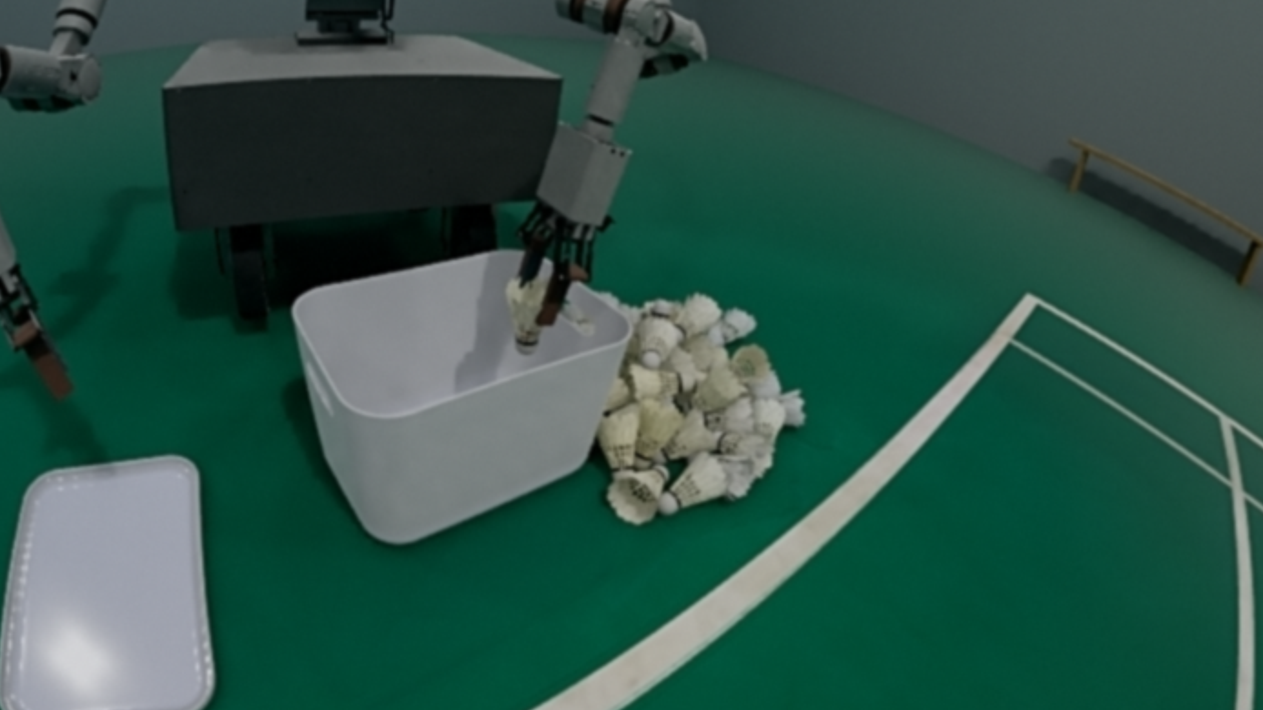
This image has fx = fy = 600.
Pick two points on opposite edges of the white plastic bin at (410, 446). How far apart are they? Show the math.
Actual span: about 32.2 cm
Opposite edges: (316, 424), (620, 362)
Span in the image = sqrt((620 - 316)^2 + (424 - 362)^2) = 310 px
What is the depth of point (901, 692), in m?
0.47
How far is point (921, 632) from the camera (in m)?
0.53
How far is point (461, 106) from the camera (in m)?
0.79
